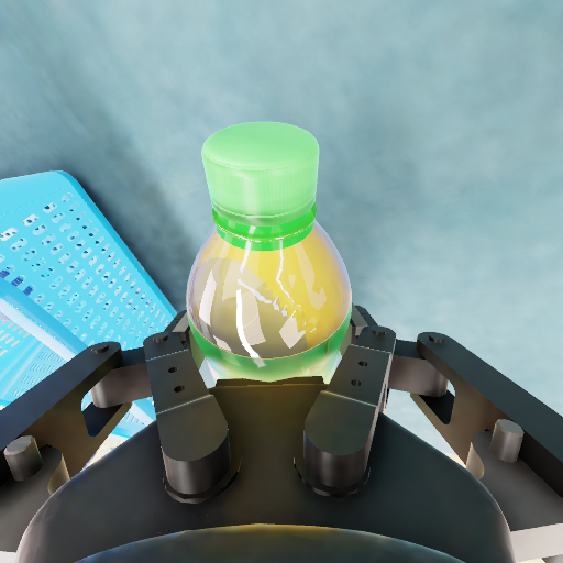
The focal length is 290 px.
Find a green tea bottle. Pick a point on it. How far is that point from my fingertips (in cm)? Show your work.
Where the fingertips would meet: pixel (272, 316), depth ≈ 15.0 cm
Green tea bottle: pixel (268, 308), depth ≈ 8.5 cm
Forward = object depth - fingertip depth = 8.5 - 15.0 = -6.5 cm
Right of the fingertips ≈ 0.1 cm
Down from the fingertips ≈ -1.0 cm
Distance = √(forward² + right² + down²) = √((-6.5)² + 0.1² + (-1.0)²) = 6.6 cm
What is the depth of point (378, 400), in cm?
6.5
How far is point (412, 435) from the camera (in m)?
0.063
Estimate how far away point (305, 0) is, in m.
0.115
